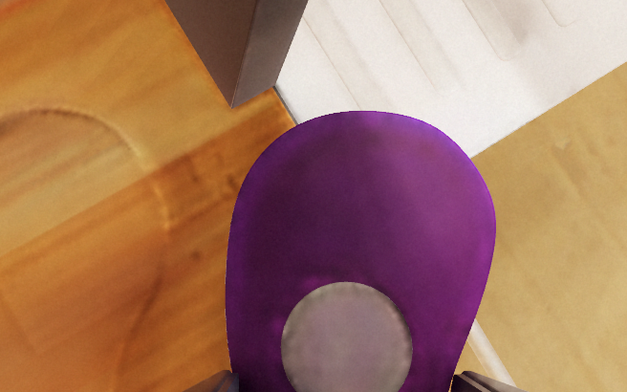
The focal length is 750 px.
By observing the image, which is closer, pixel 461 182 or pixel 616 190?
pixel 461 182

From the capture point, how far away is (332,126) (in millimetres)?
116

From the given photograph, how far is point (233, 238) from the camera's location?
11.2 cm

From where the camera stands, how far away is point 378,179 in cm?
11.4

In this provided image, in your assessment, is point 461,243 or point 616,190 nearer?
point 461,243

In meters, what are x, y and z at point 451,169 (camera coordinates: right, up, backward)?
(0.021, 0.004, -0.114)

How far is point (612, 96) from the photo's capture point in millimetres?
301

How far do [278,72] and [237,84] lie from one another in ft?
0.042

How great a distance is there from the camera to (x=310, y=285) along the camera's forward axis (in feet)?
0.362

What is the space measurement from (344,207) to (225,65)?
0.169 ft

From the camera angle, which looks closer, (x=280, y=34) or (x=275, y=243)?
(x=275, y=243)

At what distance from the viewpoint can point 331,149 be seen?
11.5 cm

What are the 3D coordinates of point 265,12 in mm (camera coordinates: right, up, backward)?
(-8, 29, -120)

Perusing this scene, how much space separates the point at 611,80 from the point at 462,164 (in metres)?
0.214

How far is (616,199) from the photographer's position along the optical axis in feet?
0.960

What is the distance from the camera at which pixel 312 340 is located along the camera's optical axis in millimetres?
108

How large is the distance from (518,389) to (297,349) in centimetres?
3.3
